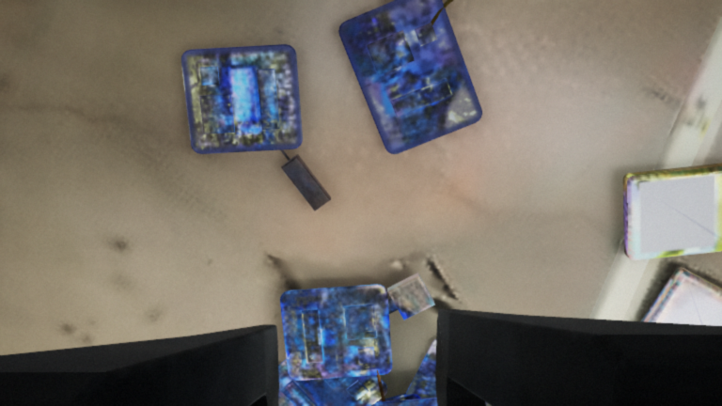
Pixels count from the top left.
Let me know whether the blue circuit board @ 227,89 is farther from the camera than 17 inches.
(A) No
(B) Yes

A

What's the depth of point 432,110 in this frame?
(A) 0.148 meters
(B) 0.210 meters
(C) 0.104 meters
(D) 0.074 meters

B

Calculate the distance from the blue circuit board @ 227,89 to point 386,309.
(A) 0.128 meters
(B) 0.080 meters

B

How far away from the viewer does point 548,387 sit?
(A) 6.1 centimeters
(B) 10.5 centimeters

A

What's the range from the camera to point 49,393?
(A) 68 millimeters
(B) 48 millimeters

B

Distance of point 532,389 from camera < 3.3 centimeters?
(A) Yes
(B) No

B

